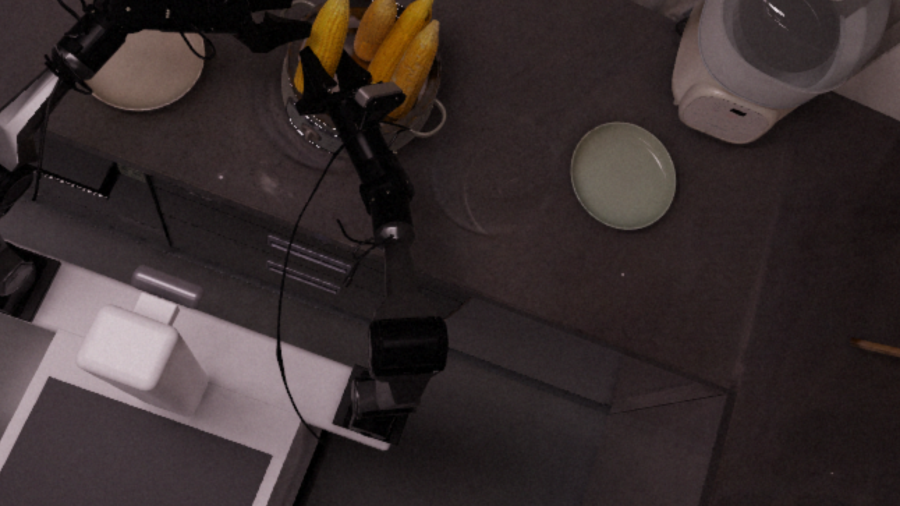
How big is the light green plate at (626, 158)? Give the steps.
Real size ≈ 19.6 cm
Edges: (623, 122), (623, 230)
Apparent size = 230 - 122 = 108 px
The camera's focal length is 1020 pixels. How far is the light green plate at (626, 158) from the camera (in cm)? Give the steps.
Distance = focal length · real size / apparent size = 1020 · 19.6 / 108 = 185.1 cm
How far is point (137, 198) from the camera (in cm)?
189.2
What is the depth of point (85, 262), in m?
2.31
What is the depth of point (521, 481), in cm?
244.1
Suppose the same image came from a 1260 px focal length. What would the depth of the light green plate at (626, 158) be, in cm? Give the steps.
Distance = focal length · real size / apparent size = 1260 · 19.6 / 108 = 228.7 cm
